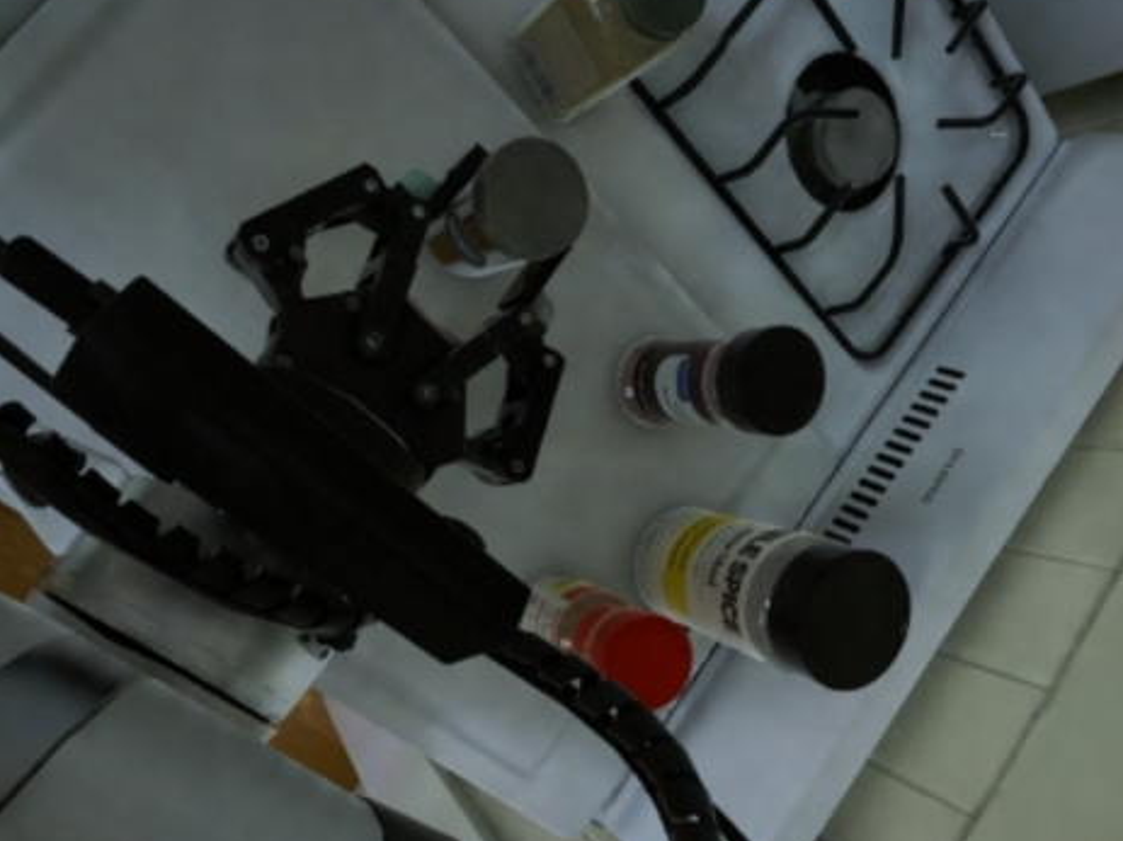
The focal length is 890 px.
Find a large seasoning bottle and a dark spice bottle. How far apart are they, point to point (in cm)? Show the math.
Large seasoning bottle: at (704, 590), depth ≈ 44.1 cm
Dark spice bottle: at (658, 367), depth ≈ 44.8 cm
Offset across the image ≈ 11.5 cm
Depth offset = 44.8 - 44.1 = 0.7 cm
Straight-line distance = √(offset across the image² + depth offset²) = √(11.5² + 0.7²) = 11.5 cm
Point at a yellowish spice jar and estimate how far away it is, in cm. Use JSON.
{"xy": [585, 39], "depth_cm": 41.3}
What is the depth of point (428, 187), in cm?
34.3
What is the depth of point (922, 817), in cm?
51.4
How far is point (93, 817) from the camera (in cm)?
17.1
